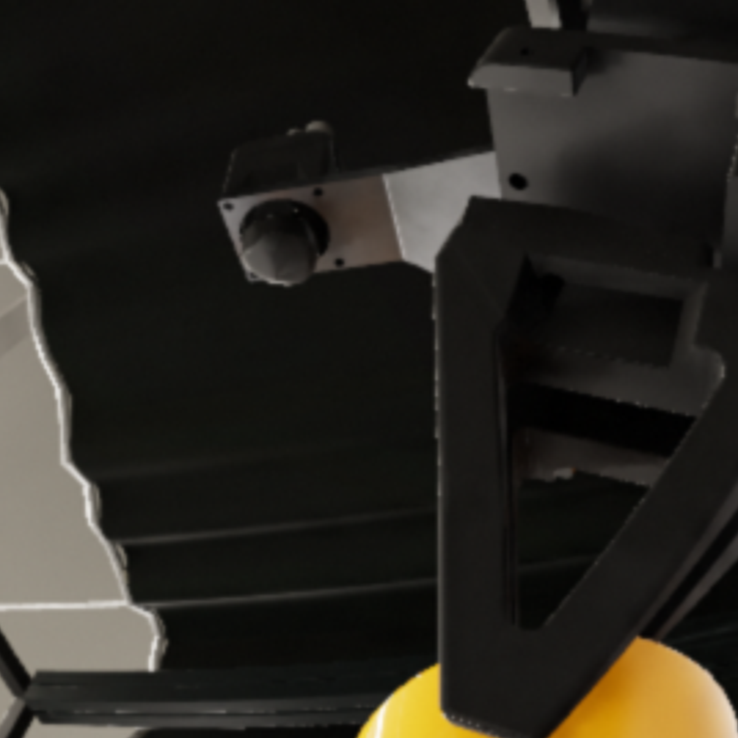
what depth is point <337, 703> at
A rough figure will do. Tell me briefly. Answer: Looks like 5ft.
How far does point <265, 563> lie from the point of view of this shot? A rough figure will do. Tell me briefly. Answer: It's about 5ft away.
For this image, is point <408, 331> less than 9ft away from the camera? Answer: Yes
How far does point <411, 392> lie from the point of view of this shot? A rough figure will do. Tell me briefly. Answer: Maybe 5ft.
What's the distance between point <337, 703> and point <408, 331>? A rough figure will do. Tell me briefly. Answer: About 2ft apart.
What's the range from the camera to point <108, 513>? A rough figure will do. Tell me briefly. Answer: The depth is 5ft.
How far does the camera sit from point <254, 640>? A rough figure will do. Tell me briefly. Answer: Somewhere near 6ft.
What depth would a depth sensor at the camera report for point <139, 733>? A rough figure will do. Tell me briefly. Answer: 5ft.
